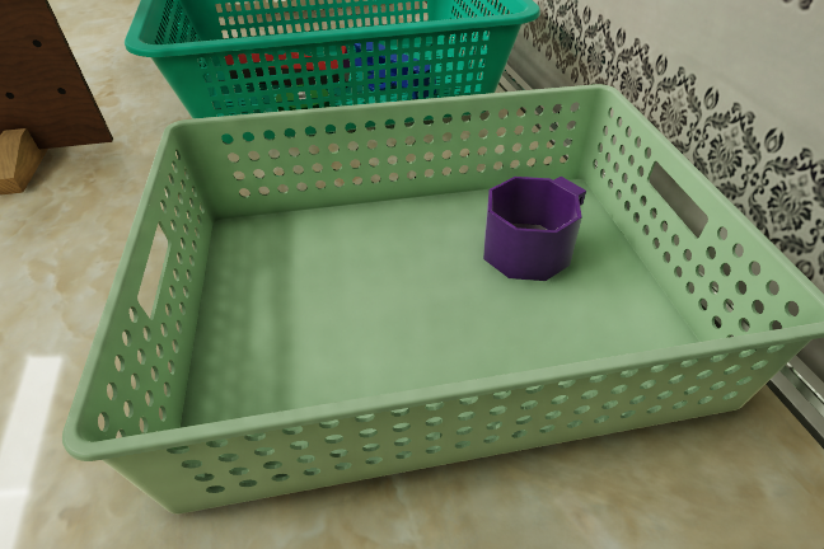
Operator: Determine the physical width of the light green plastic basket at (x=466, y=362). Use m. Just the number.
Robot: 0.342
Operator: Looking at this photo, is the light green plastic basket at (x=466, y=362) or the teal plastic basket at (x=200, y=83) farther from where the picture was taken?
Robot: teal plastic basket
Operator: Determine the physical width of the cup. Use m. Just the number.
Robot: 0.062
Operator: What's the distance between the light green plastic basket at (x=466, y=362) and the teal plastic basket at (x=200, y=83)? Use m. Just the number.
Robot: 0.326
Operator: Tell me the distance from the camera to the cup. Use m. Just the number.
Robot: 0.394
